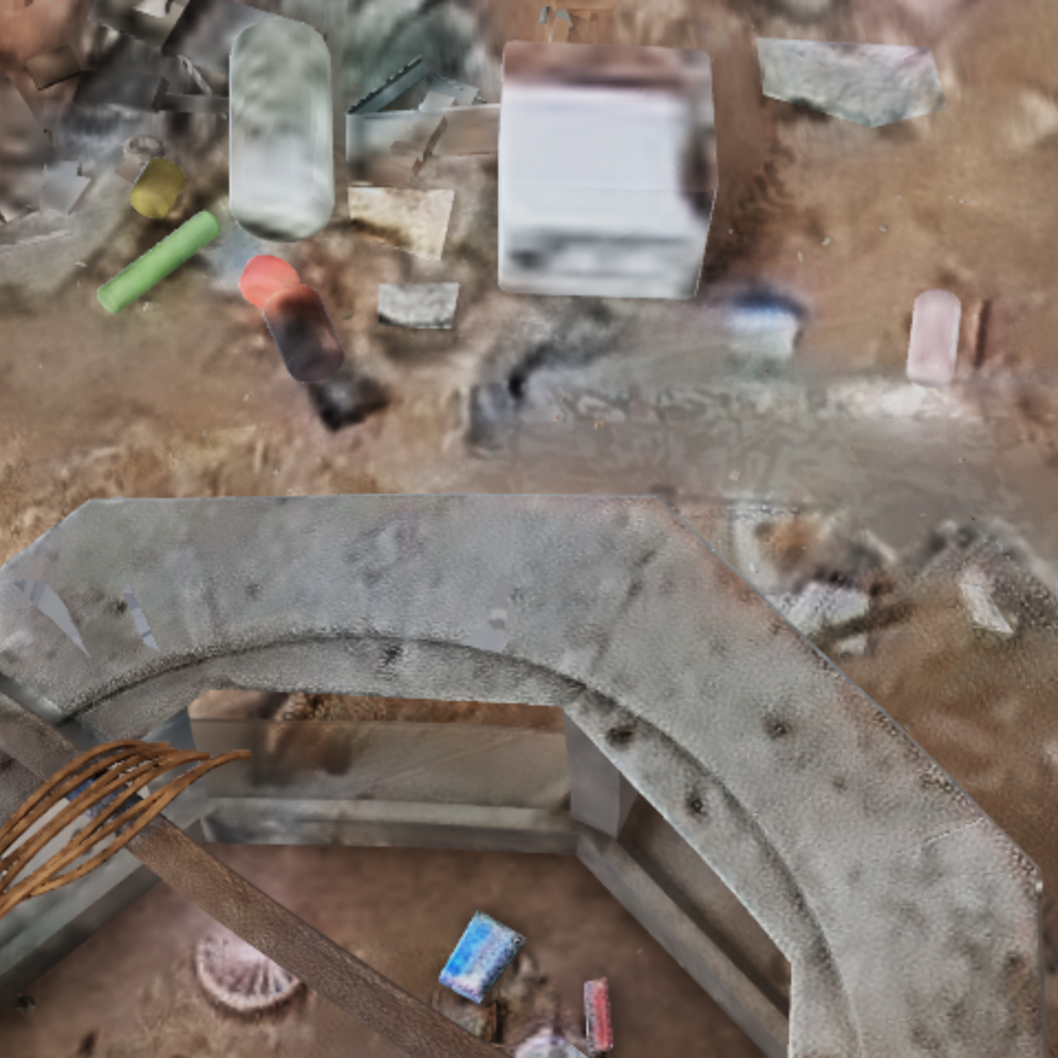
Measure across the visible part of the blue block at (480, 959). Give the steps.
True size ≈ 3.7 cm
Opposite edges: (460, 993), (502, 924)
Apparent size = √((502 - 460)² + (993 - 924)²) = 81 px
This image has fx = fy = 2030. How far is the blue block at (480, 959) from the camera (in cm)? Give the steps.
Distance from the camera = focal length · true size / apparent size = 2030 · 3.7 / 81 = 92.7 cm
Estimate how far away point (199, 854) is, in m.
0.578
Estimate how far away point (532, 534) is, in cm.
64.7
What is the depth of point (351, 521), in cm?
64.3
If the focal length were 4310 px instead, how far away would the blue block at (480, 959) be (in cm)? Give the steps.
Distance from the camera = focal length · true size / apparent size = 4310 · 3.7 / 81 = 196.9 cm
